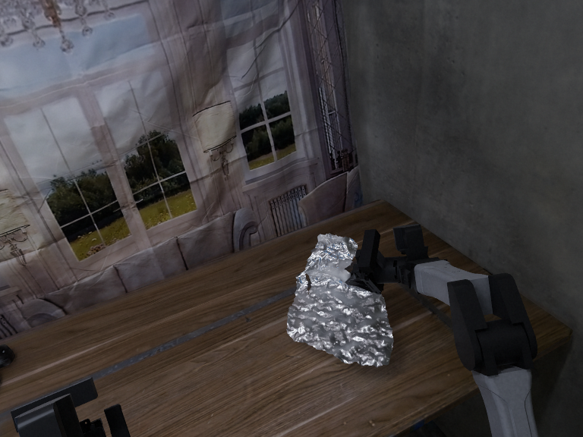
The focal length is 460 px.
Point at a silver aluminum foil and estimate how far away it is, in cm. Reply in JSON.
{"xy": [328, 312], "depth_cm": 108.1}
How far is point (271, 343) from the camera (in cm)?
112.4
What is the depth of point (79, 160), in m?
1.056
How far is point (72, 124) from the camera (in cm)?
101.3
